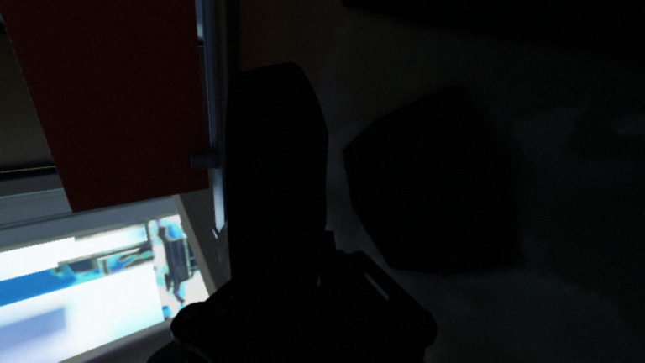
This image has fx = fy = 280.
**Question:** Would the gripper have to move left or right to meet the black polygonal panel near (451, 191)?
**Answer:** right

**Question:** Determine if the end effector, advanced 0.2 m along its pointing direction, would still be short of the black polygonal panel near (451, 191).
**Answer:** no

